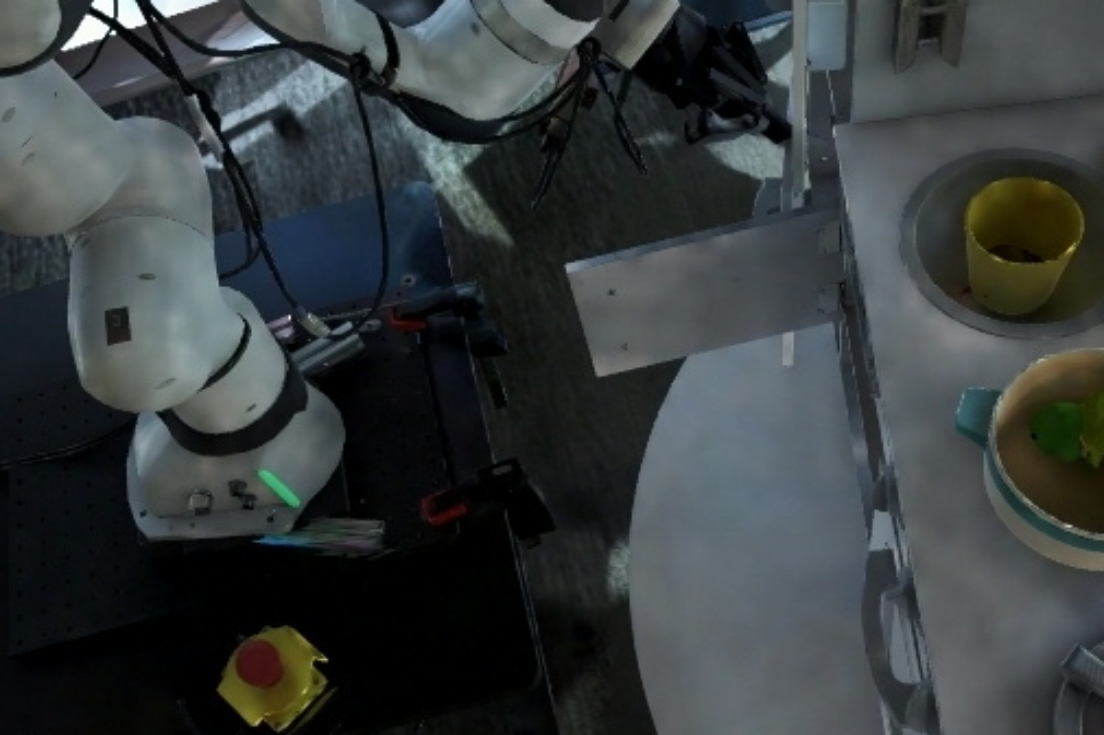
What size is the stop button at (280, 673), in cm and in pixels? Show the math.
Real span ≈ 8.3 cm
Edge pixels: (240, 714), (310, 644)
Span in pixels = √((310 - 240)² + (714 - 644)²) = 99 px
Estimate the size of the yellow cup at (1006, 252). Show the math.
Real span ≈ 9.8 cm
Edge pixels: (980, 301), (1046, 181)
Span in pixels = √((1046 - 980)² + (301 - 181)²) = 137 px
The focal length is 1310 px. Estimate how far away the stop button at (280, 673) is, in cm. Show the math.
Distance = focal length × real span / span in pixels = 1310 × 8.3 / 99 = 109.8 cm
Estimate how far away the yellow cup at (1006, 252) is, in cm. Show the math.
Distance = focal length × real span / span in pixels = 1310 × 9.8 / 137 = 93.7 cm
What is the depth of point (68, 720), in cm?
123.2
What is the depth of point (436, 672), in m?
1.19
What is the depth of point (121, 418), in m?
1.39
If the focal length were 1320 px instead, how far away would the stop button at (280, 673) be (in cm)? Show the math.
Distance = focal length × real span / span in pixels = 1320 × 8.3 / 99 = 110.7 cm
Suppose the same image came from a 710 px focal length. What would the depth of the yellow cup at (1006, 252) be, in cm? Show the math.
Distance = focal length × real span / span in pixels = 710 × 9.8 / 137 = 50.8 cm
